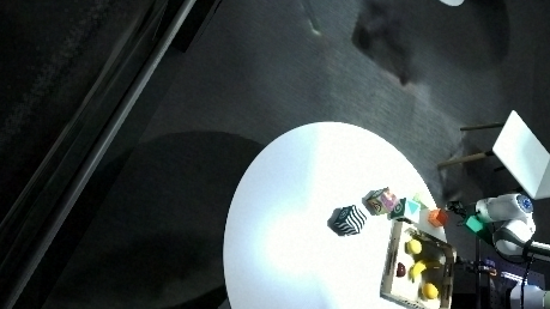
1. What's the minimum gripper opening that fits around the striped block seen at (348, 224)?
Approximately 0.11 meters.
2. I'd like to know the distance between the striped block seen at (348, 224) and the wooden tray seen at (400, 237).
Just about 0.26 meters.
